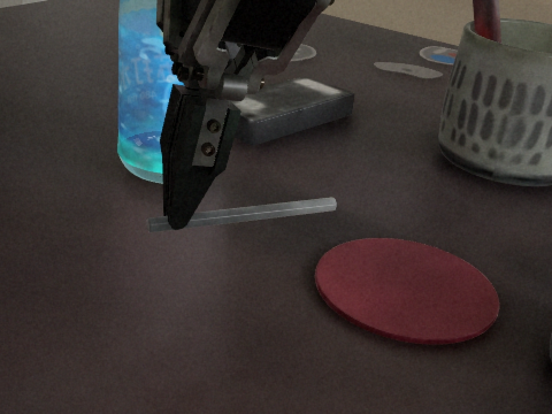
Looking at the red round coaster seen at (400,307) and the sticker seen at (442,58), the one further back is the sticker.
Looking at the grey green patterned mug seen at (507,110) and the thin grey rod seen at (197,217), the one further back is the grey green patterned mug.
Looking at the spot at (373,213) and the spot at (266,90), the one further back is the spot at (266,90).
